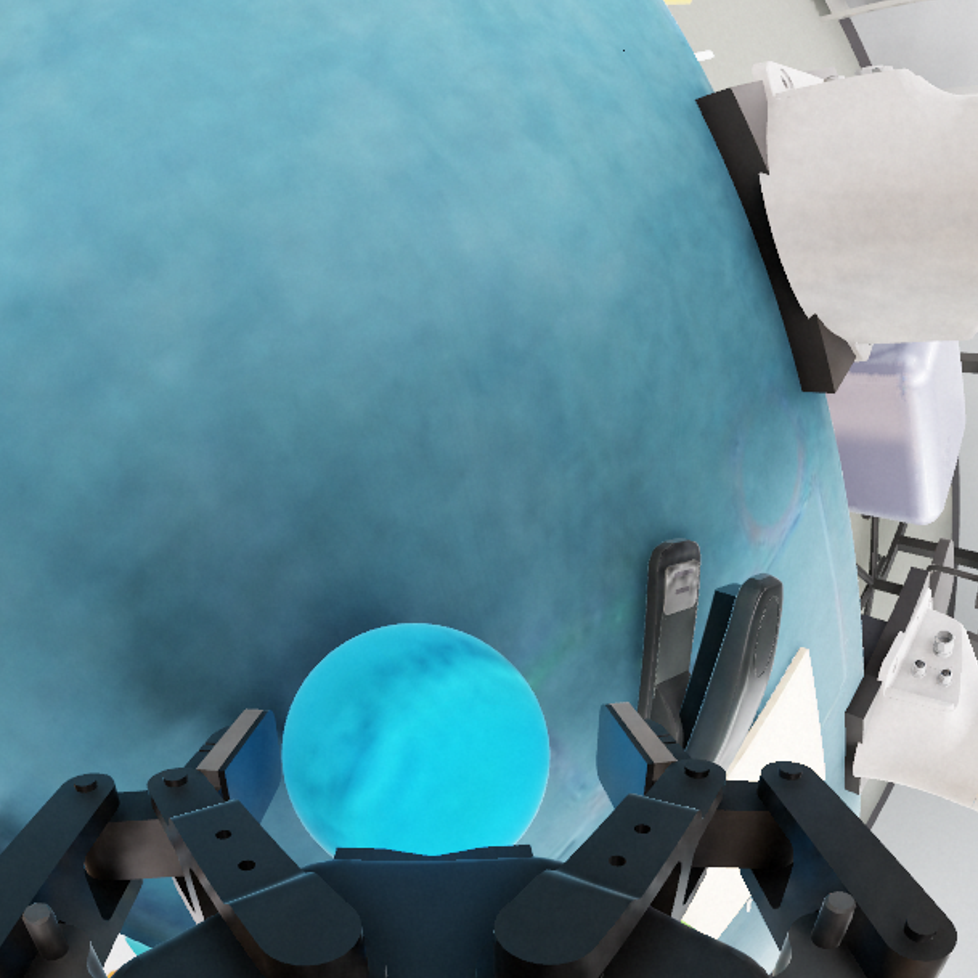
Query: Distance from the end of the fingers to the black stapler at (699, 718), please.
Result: 121 mm
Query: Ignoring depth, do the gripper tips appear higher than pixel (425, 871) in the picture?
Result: yes
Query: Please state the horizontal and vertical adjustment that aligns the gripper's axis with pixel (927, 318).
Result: right 243 mm and up 160 mm
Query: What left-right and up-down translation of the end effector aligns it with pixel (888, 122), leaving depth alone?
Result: right 195 mm and up 238 mm
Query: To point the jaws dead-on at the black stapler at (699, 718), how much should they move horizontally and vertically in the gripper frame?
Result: right 104 mm and down 25 mm
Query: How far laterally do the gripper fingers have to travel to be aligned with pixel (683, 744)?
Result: right 104 mm
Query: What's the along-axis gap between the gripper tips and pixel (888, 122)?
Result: 25 mm
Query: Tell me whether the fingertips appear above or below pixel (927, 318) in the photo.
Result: below
